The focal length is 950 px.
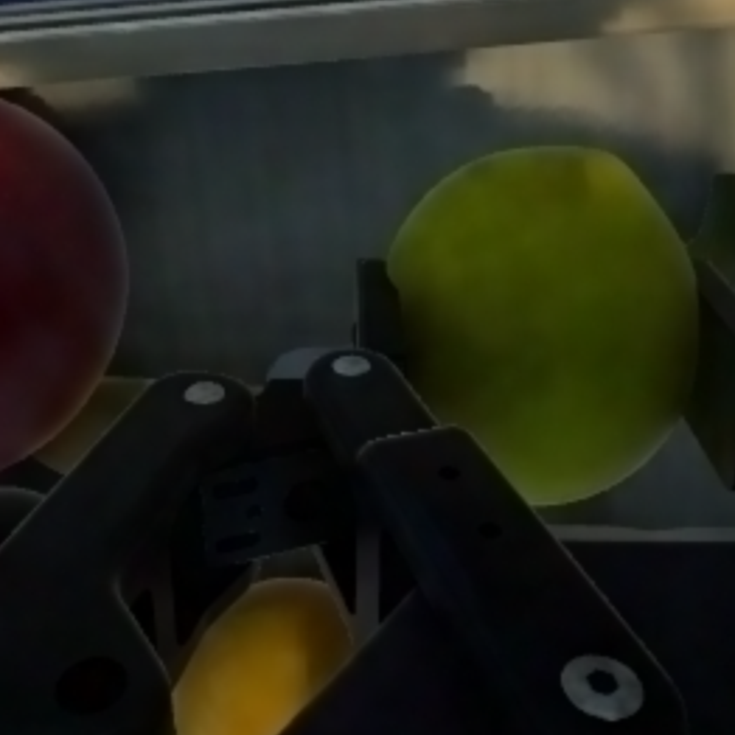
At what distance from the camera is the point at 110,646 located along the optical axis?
8.3 centimetres

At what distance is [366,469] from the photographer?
0.102 metres

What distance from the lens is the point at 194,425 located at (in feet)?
0.365

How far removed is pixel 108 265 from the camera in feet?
0.605

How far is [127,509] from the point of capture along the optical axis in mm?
98

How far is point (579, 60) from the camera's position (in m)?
0.210

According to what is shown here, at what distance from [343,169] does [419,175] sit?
1.8 cm

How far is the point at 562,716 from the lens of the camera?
72 mm

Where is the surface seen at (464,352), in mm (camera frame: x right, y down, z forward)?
(14, -3, 142)

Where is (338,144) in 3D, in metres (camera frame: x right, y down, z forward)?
(-0.007, -0.053, 0.218)

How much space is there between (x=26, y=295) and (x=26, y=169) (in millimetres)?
25

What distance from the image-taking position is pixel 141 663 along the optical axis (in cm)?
8.1

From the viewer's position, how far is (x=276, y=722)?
0.235 meters

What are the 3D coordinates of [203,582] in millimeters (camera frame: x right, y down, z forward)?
(-21, 26, 123)
